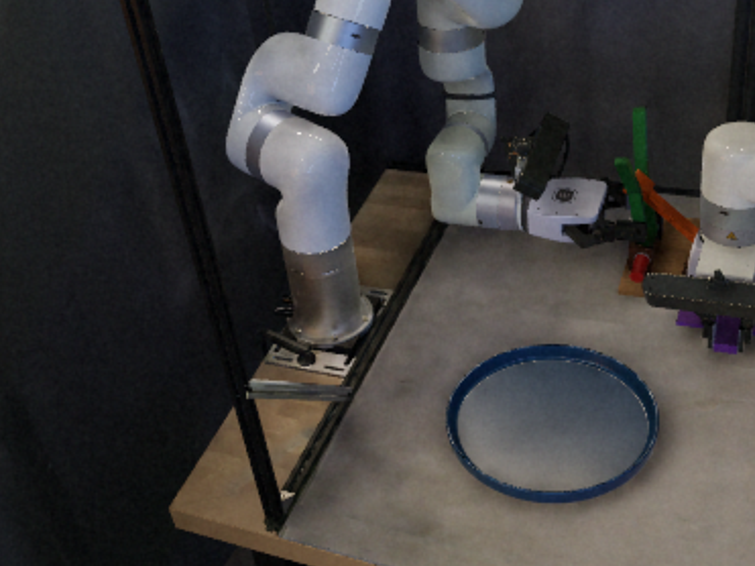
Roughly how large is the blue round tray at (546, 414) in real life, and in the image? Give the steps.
Physical size ≈ 25.3 cm
Edge pixels: (445, 423), (659, 423)
Size in the image = 659 − 445 = 214 px
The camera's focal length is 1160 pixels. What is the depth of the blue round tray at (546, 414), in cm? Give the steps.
Depth = focal length × physical size / size in the image = 1160 × 25.3 / 214 = 137.1 cm
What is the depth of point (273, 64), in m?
1.484
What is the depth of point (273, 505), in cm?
137.1
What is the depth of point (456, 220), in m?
1.714
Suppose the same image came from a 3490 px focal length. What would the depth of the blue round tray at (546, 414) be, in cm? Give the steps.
Depth = focal length × physical size / size in the image = 3490 × 25.3 / 214 = 412.6 cm
